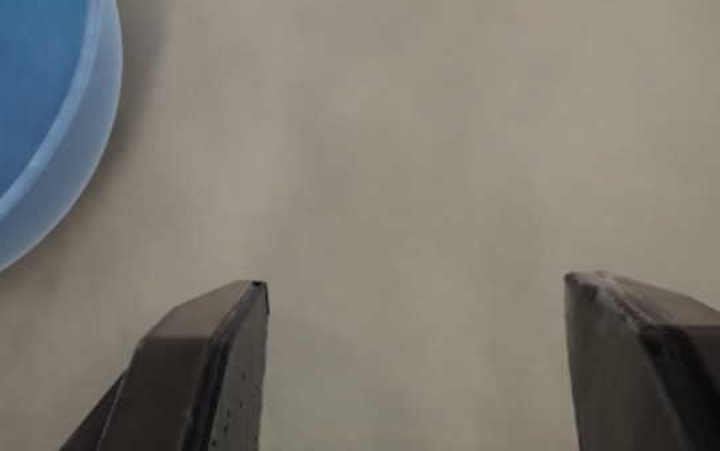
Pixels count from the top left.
depth from camera for the surface at (707, 192)
Answer in centimeters. Round it. Number only.
=> 21
What distance separates the surface at (271, 163) from the camera? Answer in centimeters. Round it. Number only.
=> 23
What depth would a depth sensor at the camera report for the surface at (311, 72)? Answer in centimeters. Round it. Number only.
=> 24
